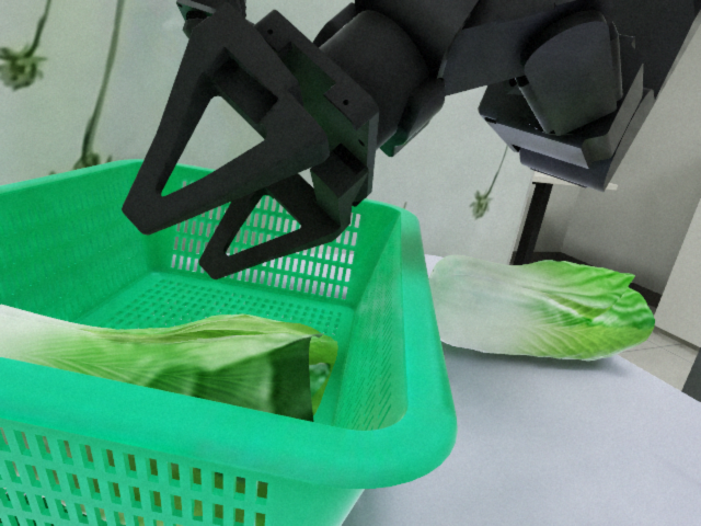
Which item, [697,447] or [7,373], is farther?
[697,447]

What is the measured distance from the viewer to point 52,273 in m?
0.32

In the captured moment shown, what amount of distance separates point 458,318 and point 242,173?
24.7cm

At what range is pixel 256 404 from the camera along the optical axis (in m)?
0.16

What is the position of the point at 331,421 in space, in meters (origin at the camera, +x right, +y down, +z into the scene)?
(-0.011, 0.091, 0.280)

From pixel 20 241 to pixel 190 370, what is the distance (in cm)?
20.0

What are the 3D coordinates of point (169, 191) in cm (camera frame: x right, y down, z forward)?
(-16.3, -6.5, 43.7)

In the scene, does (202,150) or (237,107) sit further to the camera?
(202,150)

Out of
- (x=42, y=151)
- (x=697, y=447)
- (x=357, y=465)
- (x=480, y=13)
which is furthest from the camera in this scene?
(x=42, y=151)

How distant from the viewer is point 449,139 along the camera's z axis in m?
0.65

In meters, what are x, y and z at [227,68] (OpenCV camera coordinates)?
(-0.047, -0.074, 0.185)

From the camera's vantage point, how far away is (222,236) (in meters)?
0.28

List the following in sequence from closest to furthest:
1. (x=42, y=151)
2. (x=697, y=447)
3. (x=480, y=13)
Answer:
(x=480, y=13)
(x=697, y=447)
(x=42, y=151)

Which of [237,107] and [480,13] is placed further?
[480,13]

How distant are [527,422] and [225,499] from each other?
23.4cm

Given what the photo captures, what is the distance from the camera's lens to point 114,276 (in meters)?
0.38

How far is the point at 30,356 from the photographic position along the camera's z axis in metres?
0.17

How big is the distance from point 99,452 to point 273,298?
0.28 m

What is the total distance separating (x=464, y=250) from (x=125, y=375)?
1.998 feet

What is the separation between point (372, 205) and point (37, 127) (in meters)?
0.31

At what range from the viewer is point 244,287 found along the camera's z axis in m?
0.44

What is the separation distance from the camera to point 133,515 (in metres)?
0.16

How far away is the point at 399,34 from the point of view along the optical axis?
225 millimetres
